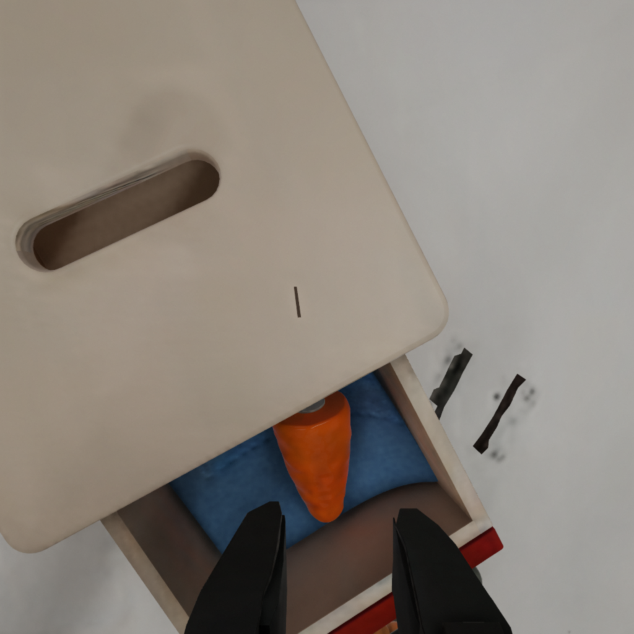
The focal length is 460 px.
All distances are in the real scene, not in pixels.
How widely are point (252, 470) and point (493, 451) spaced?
0.486 ft

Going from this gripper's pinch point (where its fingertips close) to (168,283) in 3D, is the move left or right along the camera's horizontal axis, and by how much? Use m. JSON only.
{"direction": "left", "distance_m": 0.050}

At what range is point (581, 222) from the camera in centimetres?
27.0

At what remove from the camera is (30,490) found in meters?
0.132

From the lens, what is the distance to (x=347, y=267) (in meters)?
0.141

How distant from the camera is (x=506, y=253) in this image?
26.5cm

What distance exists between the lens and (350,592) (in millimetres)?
166

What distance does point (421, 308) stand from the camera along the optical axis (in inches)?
5.69

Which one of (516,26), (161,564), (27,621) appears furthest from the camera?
(516,26)

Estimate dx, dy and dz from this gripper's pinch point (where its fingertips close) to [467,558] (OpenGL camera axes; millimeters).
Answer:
(49, -24, -41)

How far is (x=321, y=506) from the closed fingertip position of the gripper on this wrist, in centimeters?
6.5

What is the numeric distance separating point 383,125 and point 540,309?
14.0 centimetres

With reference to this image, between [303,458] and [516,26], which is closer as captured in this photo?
[303,458]

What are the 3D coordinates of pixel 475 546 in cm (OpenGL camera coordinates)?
(5.8, -8.4, -16.8)

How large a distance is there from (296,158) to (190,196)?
0.361 ft

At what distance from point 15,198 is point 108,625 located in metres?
0.231

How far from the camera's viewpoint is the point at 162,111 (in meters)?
0.132

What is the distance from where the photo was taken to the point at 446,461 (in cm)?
16.4

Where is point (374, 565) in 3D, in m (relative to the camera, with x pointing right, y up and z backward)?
(0.022, -0.094, -0.172)

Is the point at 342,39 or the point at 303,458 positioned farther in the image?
the point at 342,39

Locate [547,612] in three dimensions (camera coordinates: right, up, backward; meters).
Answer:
(0.139, -0.178, -0.277)

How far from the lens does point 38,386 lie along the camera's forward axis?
0.429 ft

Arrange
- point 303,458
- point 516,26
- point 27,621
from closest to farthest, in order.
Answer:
1. point 303,458
2. point 27,621
3. point 516,26

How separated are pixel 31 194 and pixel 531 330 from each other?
0.830 ft

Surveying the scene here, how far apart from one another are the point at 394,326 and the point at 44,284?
103 mm

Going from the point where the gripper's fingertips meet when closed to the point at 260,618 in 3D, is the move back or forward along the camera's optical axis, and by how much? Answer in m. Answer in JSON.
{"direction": "back", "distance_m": 0.037}
